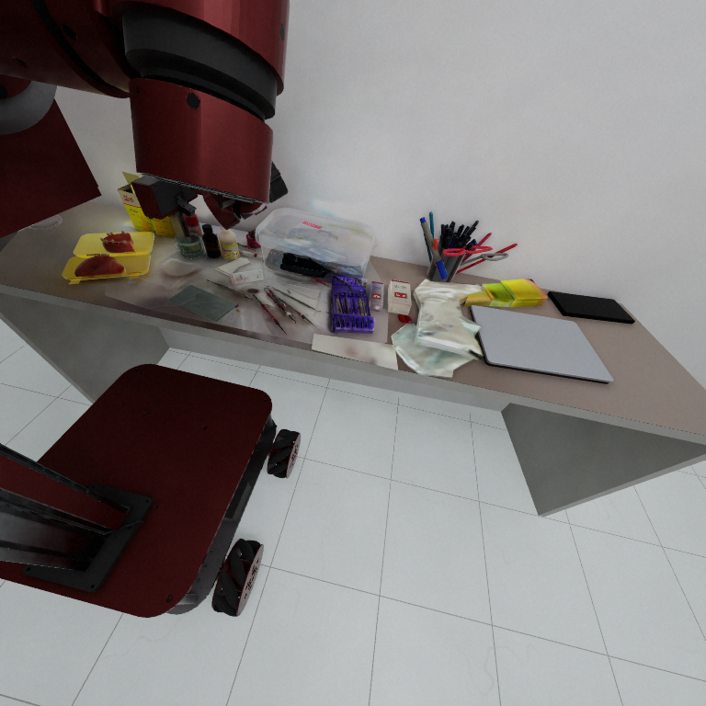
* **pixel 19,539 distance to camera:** 46.6 cm
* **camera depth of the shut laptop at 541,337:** 73.0 cm
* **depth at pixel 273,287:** 75.6 cm
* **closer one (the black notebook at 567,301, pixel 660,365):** pixel 660,365
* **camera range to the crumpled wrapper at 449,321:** 69.1 cm
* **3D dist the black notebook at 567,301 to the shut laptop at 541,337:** 25.8 cm
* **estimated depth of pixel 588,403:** 62.2 cm
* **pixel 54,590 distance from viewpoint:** 60.0 cm
